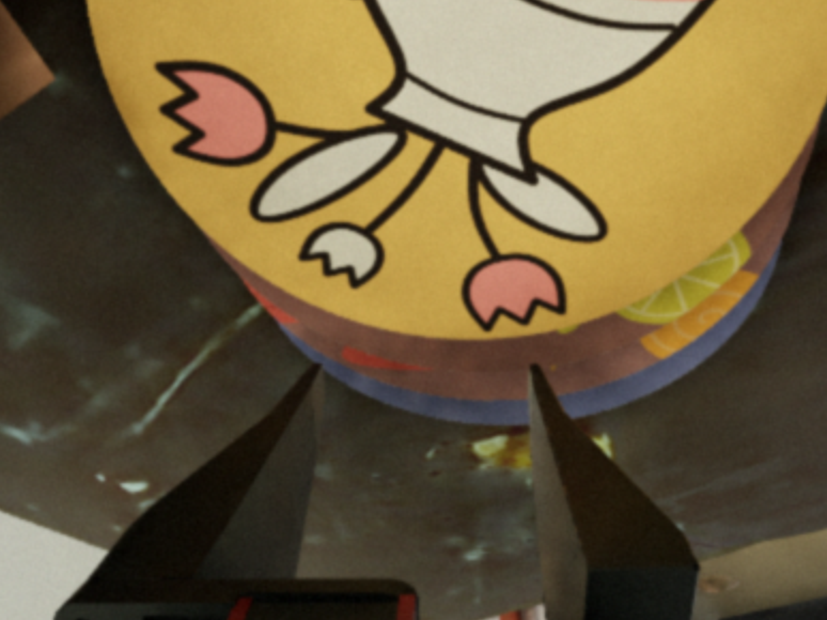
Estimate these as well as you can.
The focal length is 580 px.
Find: distance between gripper tips and point (x=65, y=231).
A) 58 mm
B) 121 mm
C) 13 mm
D) 27 mm
-> B) 121 mm
